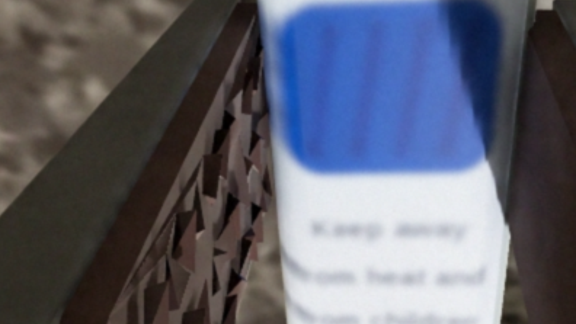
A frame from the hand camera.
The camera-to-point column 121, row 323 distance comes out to 2 inches.
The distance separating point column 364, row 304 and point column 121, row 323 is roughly 2 inches.
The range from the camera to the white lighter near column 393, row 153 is 4 inches.
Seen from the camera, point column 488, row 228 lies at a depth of 4 inches.
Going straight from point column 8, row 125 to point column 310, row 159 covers 3 inches.
